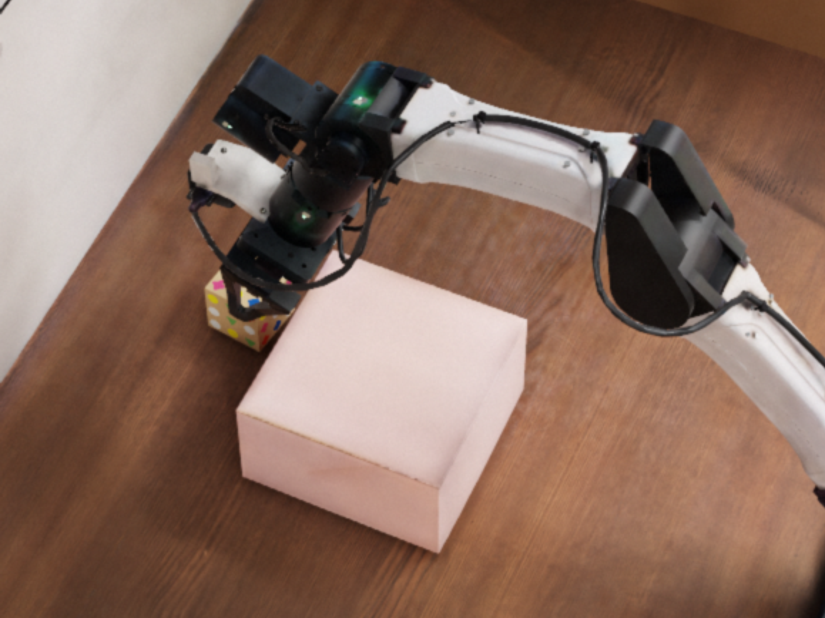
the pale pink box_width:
0.21 m
